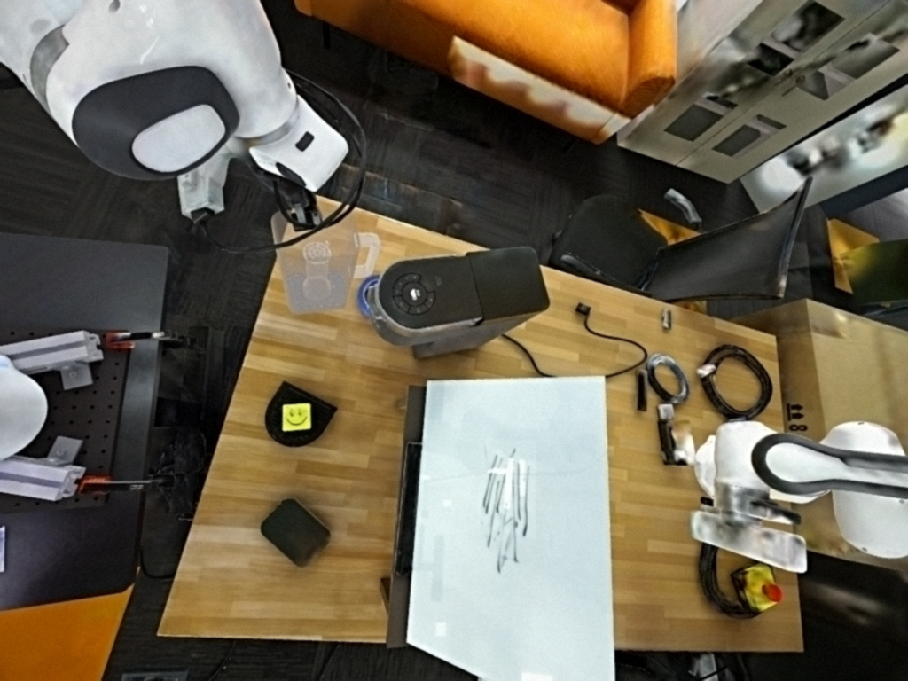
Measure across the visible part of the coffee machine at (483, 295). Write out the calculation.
Actual size ≈ 30.5 cm
Edges: (369, 316), (545, 284)
Size in the image = √((545 − 369)² + (316 − 284)²) = 179 px
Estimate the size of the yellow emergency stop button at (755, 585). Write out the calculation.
Actual size ≈ 10.2 cm
Edges: (737, 595), (773, 577)
Size in the image = √((773 − 737)² + (595 − 577)²) = 40 px
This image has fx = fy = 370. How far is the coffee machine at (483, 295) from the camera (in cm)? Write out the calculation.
Distance = focal length × actual size ÷ size in the image = 370 × 30.5 ÷ 179 = 63.0 cm
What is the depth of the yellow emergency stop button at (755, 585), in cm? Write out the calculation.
Distance = focal length × actual size ÷ size in the image = 370 × 10.2 ÷ 40 = 94.3 cm
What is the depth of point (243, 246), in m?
1.520
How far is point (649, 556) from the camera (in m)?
0.943
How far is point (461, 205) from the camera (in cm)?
187.9
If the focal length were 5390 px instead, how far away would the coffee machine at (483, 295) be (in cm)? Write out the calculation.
Distance = focal length × actual size ÷ size in the image = 5390 × 30.5 ÷ 179 = 918.4 cm
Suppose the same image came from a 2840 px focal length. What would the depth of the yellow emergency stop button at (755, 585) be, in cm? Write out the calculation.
Distance = focal length × actual size ÷ size in the image = 2840 × 10.2 ÷ 40 = 724.2 cm
